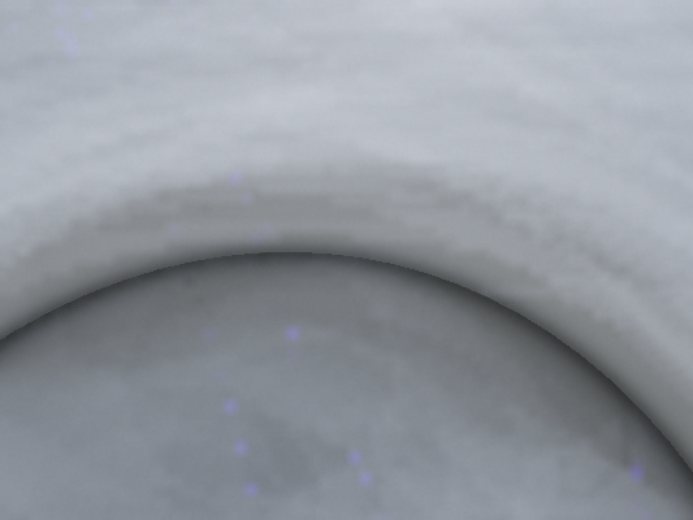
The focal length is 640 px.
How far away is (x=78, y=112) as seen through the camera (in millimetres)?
105

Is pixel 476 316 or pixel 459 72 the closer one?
pixel 459 72

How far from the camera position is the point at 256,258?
0.14m

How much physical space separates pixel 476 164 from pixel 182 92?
52mm

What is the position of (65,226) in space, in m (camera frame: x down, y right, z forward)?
(-0.006, -0.051, 0.118)

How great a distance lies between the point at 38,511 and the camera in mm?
102

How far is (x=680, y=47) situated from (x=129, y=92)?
8.2 centimetres

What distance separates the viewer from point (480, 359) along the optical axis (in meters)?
0.12

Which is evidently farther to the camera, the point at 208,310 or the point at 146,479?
the point at 208,310

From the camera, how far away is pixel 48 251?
119 millimetres

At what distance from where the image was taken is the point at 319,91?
11.2 centimetres

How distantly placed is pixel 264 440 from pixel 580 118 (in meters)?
0.07

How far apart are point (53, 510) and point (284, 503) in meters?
0.04

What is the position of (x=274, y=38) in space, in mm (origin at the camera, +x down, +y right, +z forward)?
(-36, -11, 104)

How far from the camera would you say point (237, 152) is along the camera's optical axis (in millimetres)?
121

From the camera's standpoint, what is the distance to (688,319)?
0.10m

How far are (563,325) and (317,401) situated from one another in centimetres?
5.0

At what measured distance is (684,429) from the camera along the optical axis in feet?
0.36

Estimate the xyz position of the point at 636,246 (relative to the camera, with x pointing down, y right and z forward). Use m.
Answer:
(-0.002, 0.047, 0.103)

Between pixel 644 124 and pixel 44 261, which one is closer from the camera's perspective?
pixel 644 124

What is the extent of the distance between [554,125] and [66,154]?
8.0 centimetres
